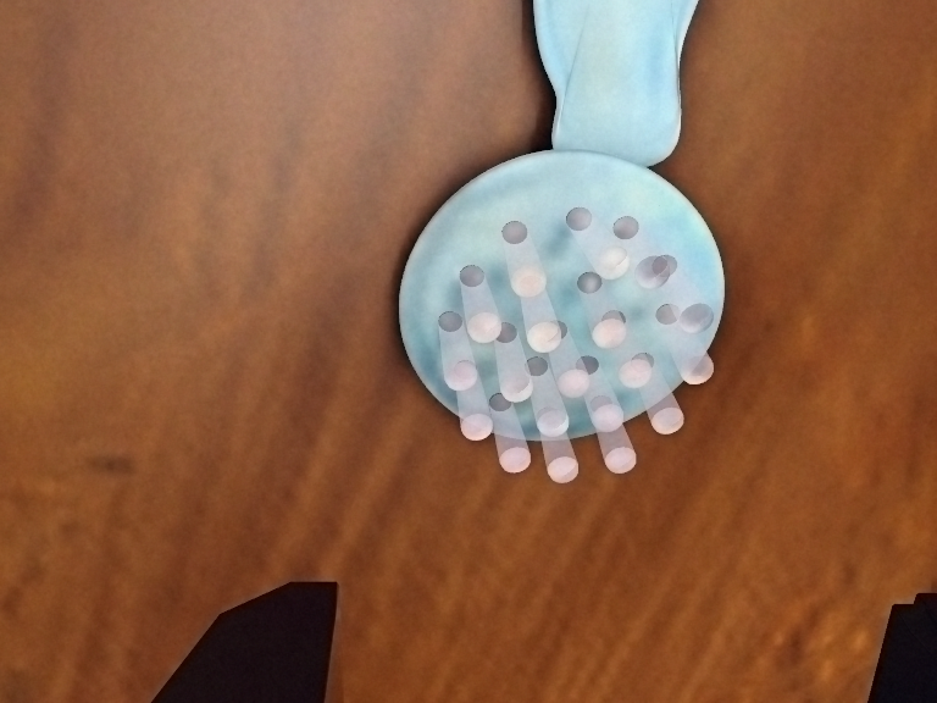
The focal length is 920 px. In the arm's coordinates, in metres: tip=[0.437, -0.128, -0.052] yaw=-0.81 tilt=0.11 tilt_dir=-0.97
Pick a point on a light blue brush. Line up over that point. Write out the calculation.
Light blue brush: at (608, 253)
Going straight down, the gripper lands at: (549, 475)
Error right in the picture ≈ 0.005 m
Error up in the picture ≈ 0.033 m
Picture right, in the arm's axes = (cos(yaw), sin(yaw)) = (cos(-0.81), sin(-0.81)) = (0.689, -0.724)
Picture up, in the arm's axes = (-sin(yaw), cos(yaw)) = (0.724, 0.689)
Move = error right × picture right + error up × picture up = 0.005 × (0.689, -0.724) + 0.033 × (0.724, 0.689) = (0.027, 0.019) m
Target = tip + move = (0.437, -0.128) + (0.027, 0.019) = (0.464, -0.109) m
Length of the move = √(0.027² + 0.019²) = 0.033 m
Lined up to begin with (within 0.02 m)? 0.033 ≥ 0.02, so no
